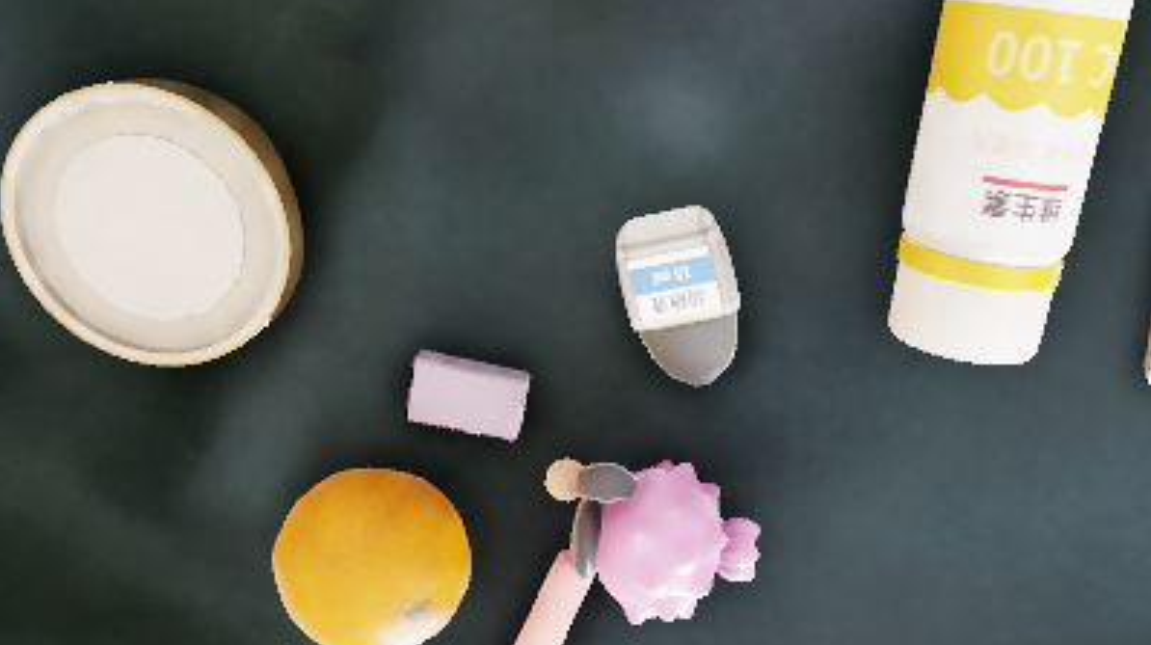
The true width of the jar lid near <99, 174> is 7.4 cm.
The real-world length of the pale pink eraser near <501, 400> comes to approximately 3.2 cm.
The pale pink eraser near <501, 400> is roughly 2.0 cm across.
